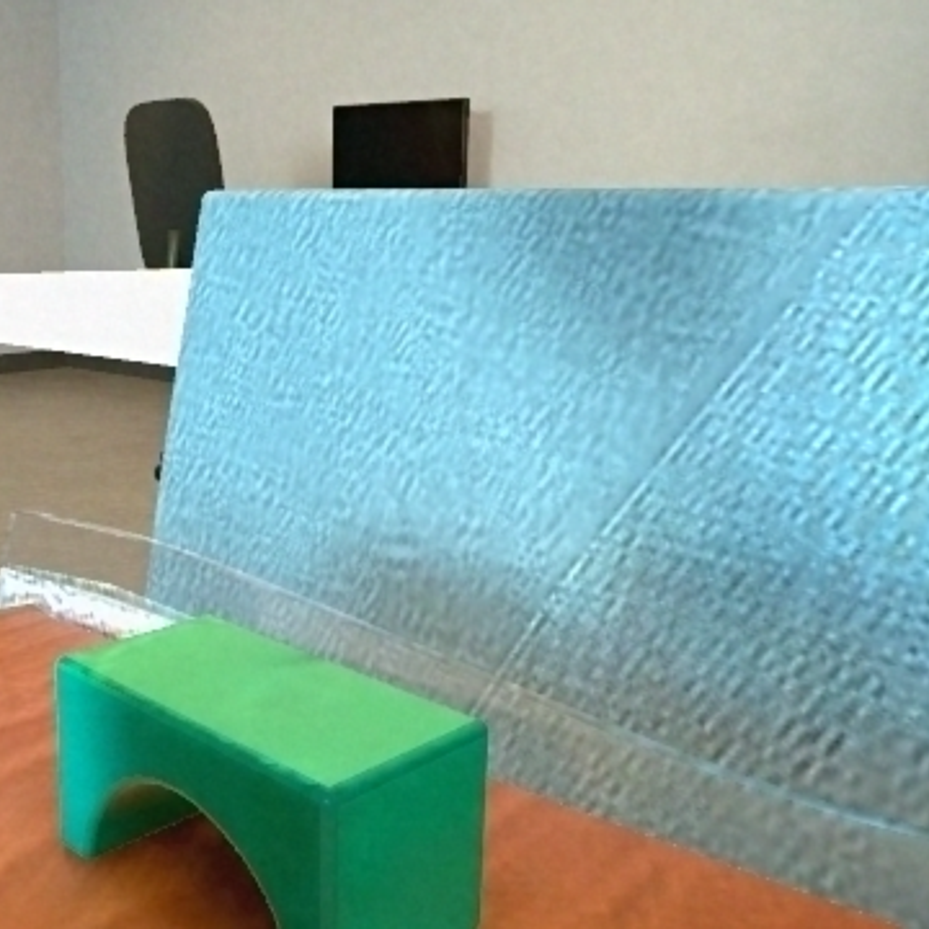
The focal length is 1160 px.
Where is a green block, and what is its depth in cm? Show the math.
Position in the image: (187, 698)
Endpoints: (57, 703), (482, 856)
Size in pixels = sqrt((482 - 57)^2 + (856 - 703)^2) = 452 px
Physical size ≈ 6.5 cm
Distance = focal length * physical size / size in pixels = 1160 * 6.5 / 452 = 16.7 cm
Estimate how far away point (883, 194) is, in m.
0.326
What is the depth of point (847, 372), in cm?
32.4
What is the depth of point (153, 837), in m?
0.183
